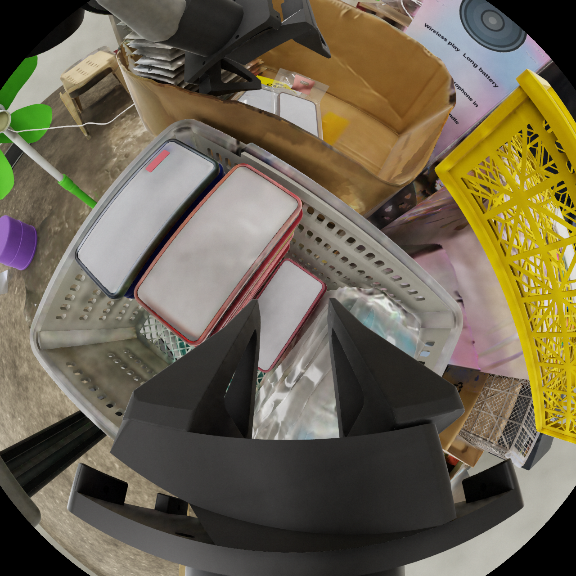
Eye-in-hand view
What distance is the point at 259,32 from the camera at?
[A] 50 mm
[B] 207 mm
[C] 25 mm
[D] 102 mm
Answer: [D] 102 mm
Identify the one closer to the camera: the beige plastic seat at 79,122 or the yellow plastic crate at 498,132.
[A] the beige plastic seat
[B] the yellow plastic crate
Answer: [B] the yellow plastic crate
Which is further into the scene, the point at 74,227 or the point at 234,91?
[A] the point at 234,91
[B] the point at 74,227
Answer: [B] the point at 74,227
